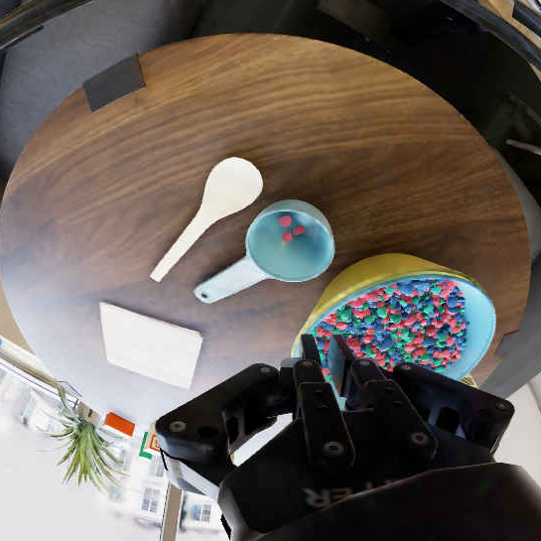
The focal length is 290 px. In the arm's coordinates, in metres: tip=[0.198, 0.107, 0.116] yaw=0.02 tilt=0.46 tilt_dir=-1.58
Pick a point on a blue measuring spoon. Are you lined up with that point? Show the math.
Blue measuring spoon: pixel (295, 265)
Where the gripper would land: (316, 321)
Error right in the picture ≈ -0.014 m
Error up in the picture ≈ 0.005 m
Picture right, in the arm's axes = (cos(yaw), sin(yaw)) = (cos(0.02), sin(0.02)) = (1.000, 0.020)
Picture up, in the arm's axes = (-sin(yaw), cos(yaw)) = (-0.020, 1.000)
Move = error right × picture right + error up × picture up = -0.014 × (1.000, 0.020) + 0.005 × (-0.020, 1.000) = (-0.014, 0.005) m
Target = tip + move = (0.198, 0.107) + (-0.014, 0.005) = (0.184, 0.112) m
Distance to move = √((-0.014)² + 0.005²) = 0.015 m
Lined up (within 0.02 m)? 0.015 < 0.02, so yes
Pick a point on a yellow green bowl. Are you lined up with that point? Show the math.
Yellow green bowl: pixel (398, 264)
Where the gripper would land: (316, 321)
Error right in the picture ≈ 0.054 m
Error up in the picture ≈ 0.033 m
Picture right, in the arm's axes = (cos(yaw), sin(yaw)) = (cos(0.02), sin(0.02)) = (1.000, 0.020)
Picture up, in the arm's axes = (-sin(yaw), cos(yaw)) = (-0.020, 1.000)
Move = error right × picture right + error up × picture up = 0.054 × (1.000, 0.020) + 0.033 × (-0.020, 1.000) = (0.053, 0.034) m
Target = tip + move = (0.198, 0.107) + (0.053, 0.034) = (0.251, 0.141) m
Distance to move = √(0.053² + 0.034²) = 0.063 m
Lined up (within 0.02 m)? 0.063 ≥ 0.02, so no
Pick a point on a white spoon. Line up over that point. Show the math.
White spoon: pixel (223, 186)
Where the gripper would land: (316, 321)
Error right in the picture ≈ -0.070 m
Error up in the picture ≈ 0.062 m
Picture right, in the arm's axes = (cos(yaw), sin(yaw)) = (cos(0.02), sin(0.02)) = (1.000, 0.020)
Picture up, in the arm's axes = (-sin(yaw), cos(yaw)) = (-0.020, 1.000)
Move = error right × picture right + error up × picture up = -0.070 × (1.000, 0.020) + 0.062 × (-0.020, 1.000) = (-0.071, 0.061) m
Target = tip + move = (0.198, 0.107) + (-0.071, 0.061) = (0.127, 0.168) m
Distance to move = √((-0.071)² + 0.061²) = 0.094 m
Lined up already (within 0.02 m)? 0.094 ≥ 0.02, so no
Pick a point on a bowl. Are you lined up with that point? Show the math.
Bowl: pixel (479, 327)
Where the gripper would land: (316, 321)
Error right in the picture ≈ 0.149 m
Error up in the picture ≈ -0.017 m
Picture right, in the arm's axes = (cos(yaw), sin(yaw)) = (cos(0.02), sin(0.02)) = (1.000, 0.020)
Picture up, in the arm's axes = (-sin(yaw), cos(yaw)) = (-0.020, 1.000)
Move = error right × picture right + error up × picture up = 0.149 × (1.000, 0.020) + (-0.017) × (-0.020, 1.000) = (0.149, -0.014) m
Target = tip + move = (0.198, 0.107) + (0.149, -0.014) = (0.347, 0.093) m
Distance to move = √(0.149² + (-0.014)²) = 0.150 m
Lined up (within 0.02 m)? 0.150 ≥ 0.02, so no
